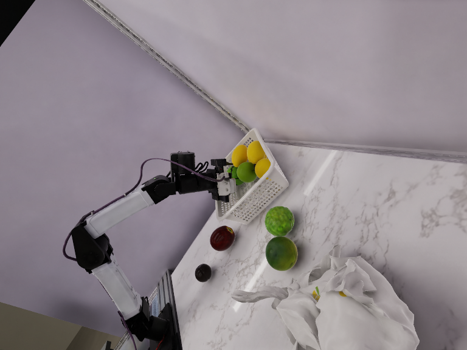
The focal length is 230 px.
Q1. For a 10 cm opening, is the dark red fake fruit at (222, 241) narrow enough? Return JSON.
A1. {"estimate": true}

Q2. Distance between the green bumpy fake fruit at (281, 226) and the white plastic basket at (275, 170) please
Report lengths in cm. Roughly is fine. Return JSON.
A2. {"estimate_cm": 17}

